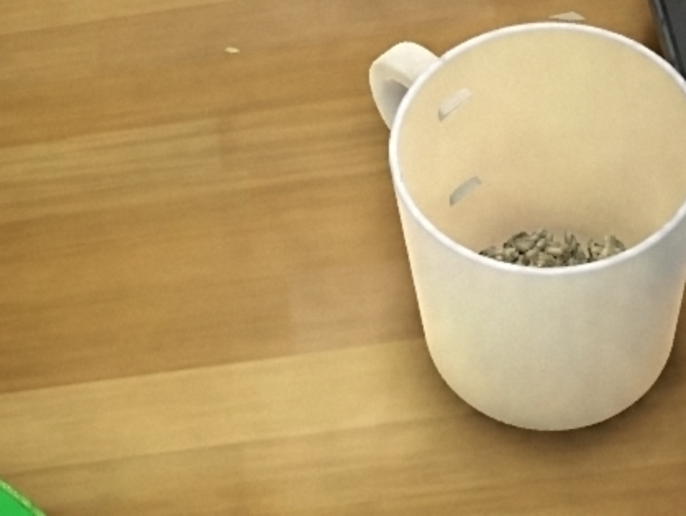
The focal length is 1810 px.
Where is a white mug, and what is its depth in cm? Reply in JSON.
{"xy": [621, 105], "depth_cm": 43.9}
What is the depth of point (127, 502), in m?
0.465
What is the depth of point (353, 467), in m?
0.461
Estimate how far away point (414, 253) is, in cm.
42.2
